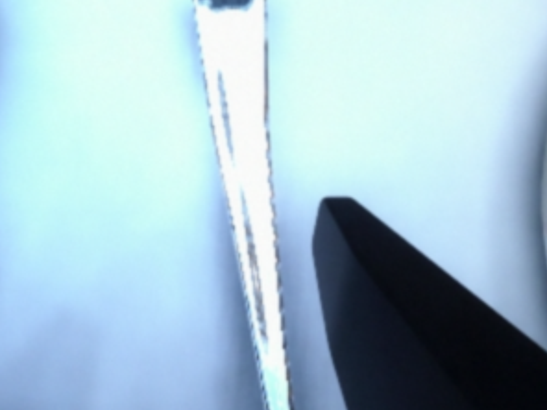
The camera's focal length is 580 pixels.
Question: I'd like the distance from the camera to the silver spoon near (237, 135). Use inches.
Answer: 5.0

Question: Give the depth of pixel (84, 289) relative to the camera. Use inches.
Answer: 4.7

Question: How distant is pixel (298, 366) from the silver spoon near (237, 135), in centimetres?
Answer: 5.1

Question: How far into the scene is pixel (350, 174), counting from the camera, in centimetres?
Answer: 13.6

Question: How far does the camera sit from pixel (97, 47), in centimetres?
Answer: 12.3

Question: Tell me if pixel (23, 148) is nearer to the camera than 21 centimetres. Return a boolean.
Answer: true

